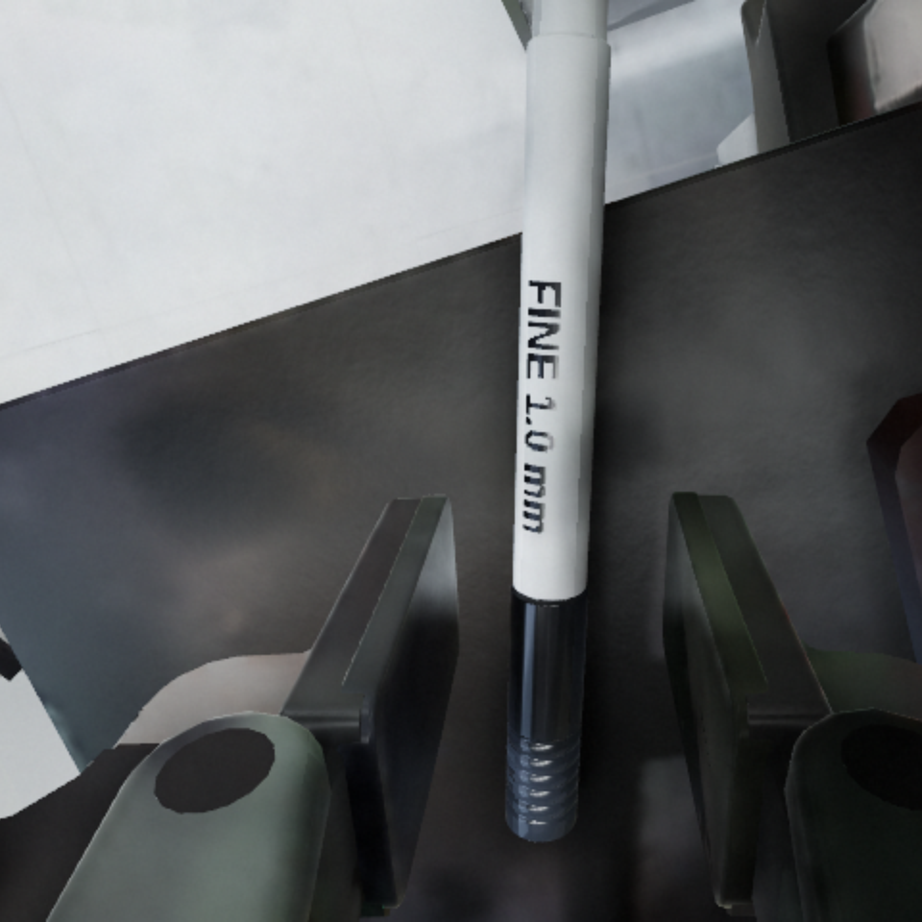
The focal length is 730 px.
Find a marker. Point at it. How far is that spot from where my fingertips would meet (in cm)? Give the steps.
Where the fingertips would meet: pixel (560, 577), depth ≈ 9.0 cm
Marker: pixel (558, 48), depth ≈ 9.3 cm
Ahead = object depth − fingertip depth = 9.3 − 9.0 = 0.3 cm
Right of the fingertips ≈ 0.0 cm
Down from the fingertips ≈ -6.6 cm
Distance = √(ahead² + right² + down²) = √(0.3² + 0.0² + (-6.6)²) = 6.6 cm
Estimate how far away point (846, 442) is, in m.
0.115
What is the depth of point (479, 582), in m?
0.126
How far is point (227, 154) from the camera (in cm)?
81.0
